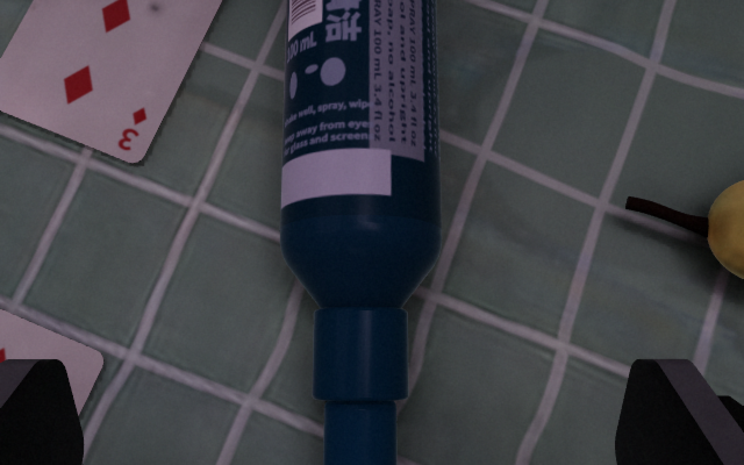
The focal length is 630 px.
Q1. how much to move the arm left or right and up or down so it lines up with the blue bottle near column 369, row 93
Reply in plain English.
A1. Needs 0.3 centimeters right and 3.1 centimeters up to point at the blue bottle near column 369, row 93.

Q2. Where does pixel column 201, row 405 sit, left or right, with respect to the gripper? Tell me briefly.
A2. Going by the photo, left.

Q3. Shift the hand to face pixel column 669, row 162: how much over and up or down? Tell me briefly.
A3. Roughly 9.4 centimeters right and 0.2 centimeters up.

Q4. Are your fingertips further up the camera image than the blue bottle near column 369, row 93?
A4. No.

